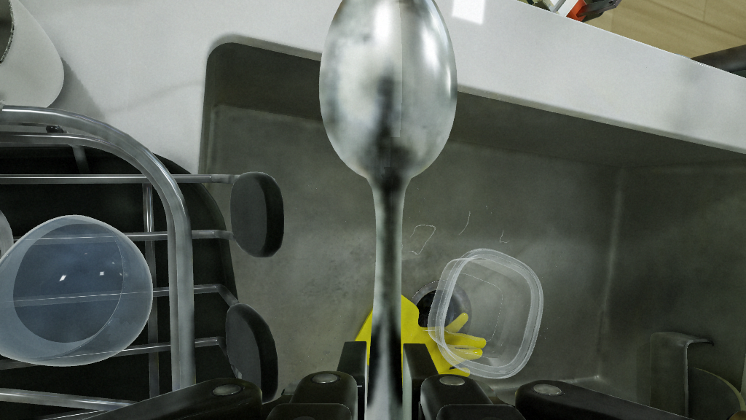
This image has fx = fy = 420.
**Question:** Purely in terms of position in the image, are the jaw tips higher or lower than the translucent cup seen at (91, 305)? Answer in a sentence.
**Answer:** In the image, the jaw tips appear lower than the translucent cup seen at (91, 305).

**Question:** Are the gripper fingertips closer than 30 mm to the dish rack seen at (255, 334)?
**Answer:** no

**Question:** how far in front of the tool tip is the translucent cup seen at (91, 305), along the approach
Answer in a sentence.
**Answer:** Along the gripper's pointing direction, the translucent cup seen at (91, 305) lies ahead of the fingertips by 38 mm.

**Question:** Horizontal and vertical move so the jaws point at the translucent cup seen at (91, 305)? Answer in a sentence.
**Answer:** Aiming the tool tip at the translucent cup seen at (91, 305) without moving forward requires 116 mm to the left and 14 mm up.

